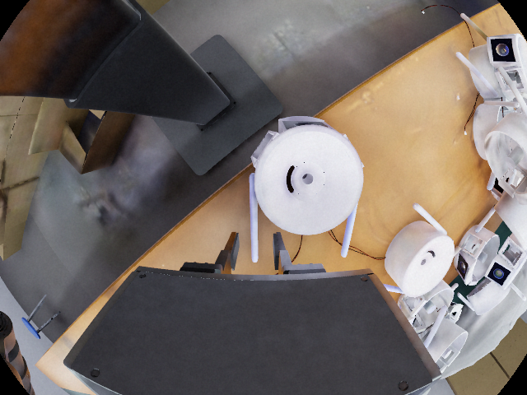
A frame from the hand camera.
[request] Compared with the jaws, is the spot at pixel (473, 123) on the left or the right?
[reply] I'm going with right.
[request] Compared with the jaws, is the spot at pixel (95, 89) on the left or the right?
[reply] I'm going with left.
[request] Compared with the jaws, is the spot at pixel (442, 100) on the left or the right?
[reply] I'm going with right.
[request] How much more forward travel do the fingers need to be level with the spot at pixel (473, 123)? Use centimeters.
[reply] Roughly 4 centimeters.
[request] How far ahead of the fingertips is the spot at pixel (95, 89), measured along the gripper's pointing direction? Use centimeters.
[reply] Around 3 centimeters to go.
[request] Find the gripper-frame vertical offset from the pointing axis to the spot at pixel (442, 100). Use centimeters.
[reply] Move 17 centimeters up.
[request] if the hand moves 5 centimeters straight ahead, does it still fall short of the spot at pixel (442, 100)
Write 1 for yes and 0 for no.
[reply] 0
